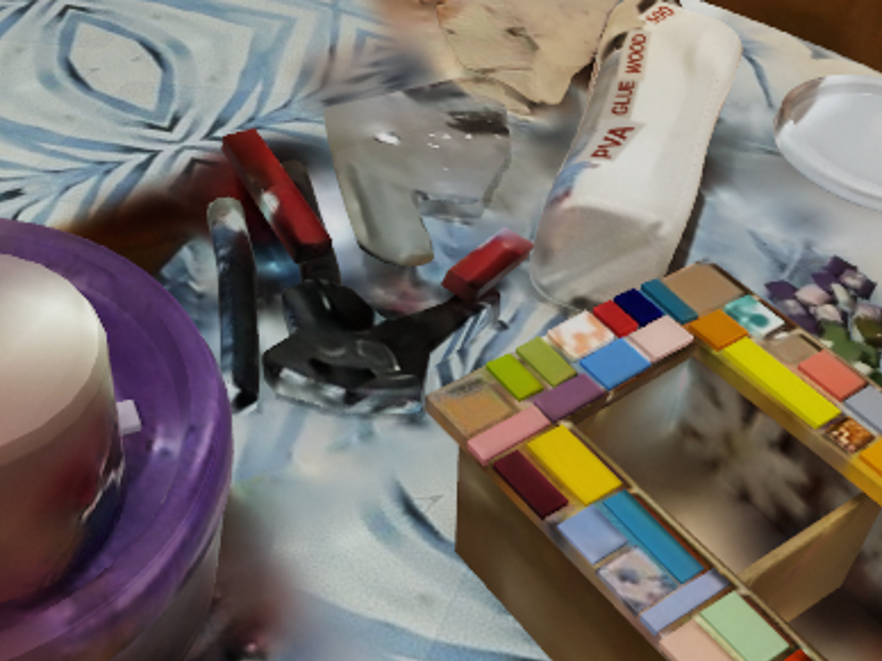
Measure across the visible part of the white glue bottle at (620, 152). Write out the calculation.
True size ≈ 5.8 cm
Edges: (575, 137), (700, 180)
Size in the image = sqrt((700 - 575)^2 + (180 - 137)^2) = 132 px
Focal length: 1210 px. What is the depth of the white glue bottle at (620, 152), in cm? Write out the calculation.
Depth = focal length * true size / size in the image = 1210 * 5.8 / 132 = 53.2 cm
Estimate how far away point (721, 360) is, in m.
0.403
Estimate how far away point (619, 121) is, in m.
0.538
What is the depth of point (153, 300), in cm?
42.1
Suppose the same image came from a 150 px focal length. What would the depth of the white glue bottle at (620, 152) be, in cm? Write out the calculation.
Depth = focal length * true size / size in the image = 150 * 5.8 / 132 = 6.6 cm
